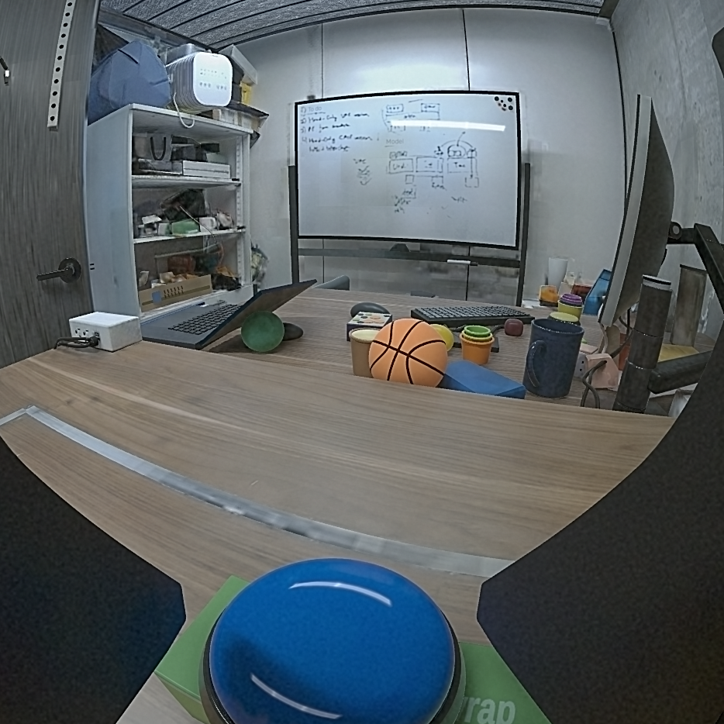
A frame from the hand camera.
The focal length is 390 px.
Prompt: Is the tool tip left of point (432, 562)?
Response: yes

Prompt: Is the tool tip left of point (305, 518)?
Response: no

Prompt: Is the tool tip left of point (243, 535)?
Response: no

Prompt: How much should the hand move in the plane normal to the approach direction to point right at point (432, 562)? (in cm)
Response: right by 6.6cm, down by 6.4cm

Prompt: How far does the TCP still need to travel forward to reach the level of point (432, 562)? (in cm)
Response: 14.2cm

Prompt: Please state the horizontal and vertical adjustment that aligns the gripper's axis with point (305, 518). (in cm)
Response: left by 1.7cm, down by 4.7cm

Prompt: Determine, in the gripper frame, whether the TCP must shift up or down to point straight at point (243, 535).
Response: down

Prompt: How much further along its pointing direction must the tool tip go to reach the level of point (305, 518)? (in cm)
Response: 18.6cm

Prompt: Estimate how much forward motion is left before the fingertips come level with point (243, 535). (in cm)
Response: 16.8cm

